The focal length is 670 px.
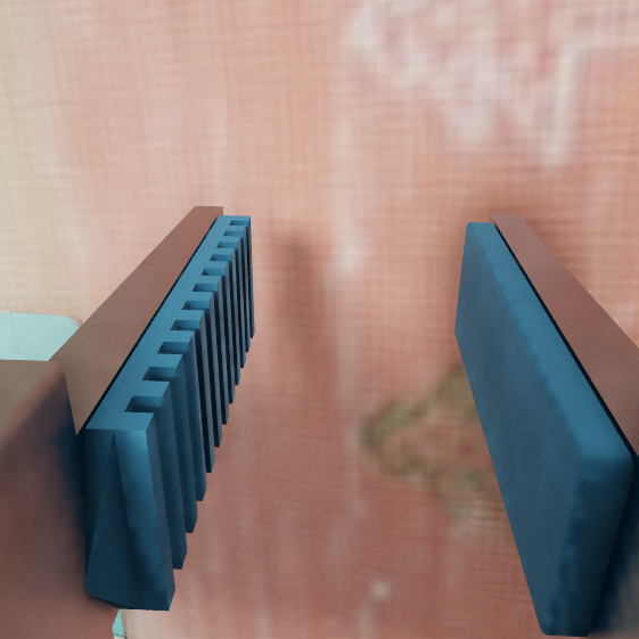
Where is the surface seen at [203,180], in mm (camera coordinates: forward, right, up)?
(119, -20, 24)

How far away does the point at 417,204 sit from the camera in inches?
4.37

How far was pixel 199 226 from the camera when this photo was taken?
7.8 cm

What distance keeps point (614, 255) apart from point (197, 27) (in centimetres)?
7.7

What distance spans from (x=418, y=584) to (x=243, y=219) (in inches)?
3.55

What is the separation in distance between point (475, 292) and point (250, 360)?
6.2 cm

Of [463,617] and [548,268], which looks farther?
[463,617]

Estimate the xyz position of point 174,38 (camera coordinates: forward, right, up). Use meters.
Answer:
(0.112, -0.024, 0.047)

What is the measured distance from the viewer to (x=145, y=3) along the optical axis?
0.111 metres

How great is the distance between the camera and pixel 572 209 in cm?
10.5

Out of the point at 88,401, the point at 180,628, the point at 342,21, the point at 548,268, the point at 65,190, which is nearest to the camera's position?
the point at 88,401

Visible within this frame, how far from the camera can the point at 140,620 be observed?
0.515 ft

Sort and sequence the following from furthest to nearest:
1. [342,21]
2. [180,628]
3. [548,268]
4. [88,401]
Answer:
[180,628] → [342,21] → [548,268] → [88,401]

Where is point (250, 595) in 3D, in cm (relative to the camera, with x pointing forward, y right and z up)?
(14.6, -1.5, -6.1)

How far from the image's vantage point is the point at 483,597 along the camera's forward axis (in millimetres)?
132

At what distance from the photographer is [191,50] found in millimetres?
112

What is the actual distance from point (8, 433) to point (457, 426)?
0.325 ft

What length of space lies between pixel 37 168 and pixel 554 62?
92 mm

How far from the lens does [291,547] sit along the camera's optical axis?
140mm

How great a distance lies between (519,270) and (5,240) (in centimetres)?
10.5

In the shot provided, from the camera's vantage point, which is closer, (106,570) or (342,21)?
(106,570)

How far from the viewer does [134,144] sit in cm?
11.9

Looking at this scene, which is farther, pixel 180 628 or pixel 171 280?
pixel 180 628
